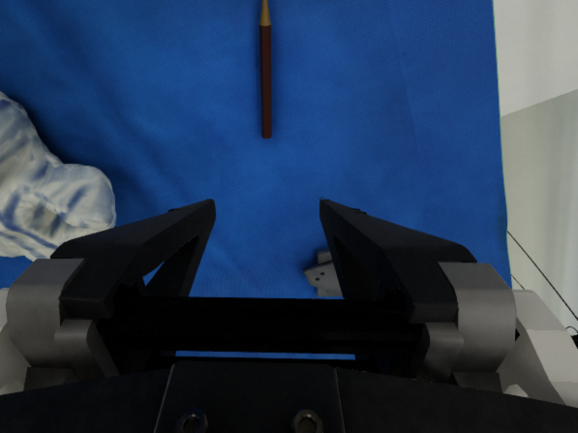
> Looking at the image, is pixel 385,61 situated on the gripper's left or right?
right
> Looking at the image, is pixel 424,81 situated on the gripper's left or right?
right
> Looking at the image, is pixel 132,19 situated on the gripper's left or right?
left
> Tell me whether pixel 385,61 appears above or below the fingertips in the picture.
above
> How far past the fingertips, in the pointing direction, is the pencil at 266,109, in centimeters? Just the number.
7.9
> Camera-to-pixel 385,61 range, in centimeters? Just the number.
20.5
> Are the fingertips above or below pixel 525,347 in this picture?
above
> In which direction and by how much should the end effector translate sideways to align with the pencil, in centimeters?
0.3 to the left
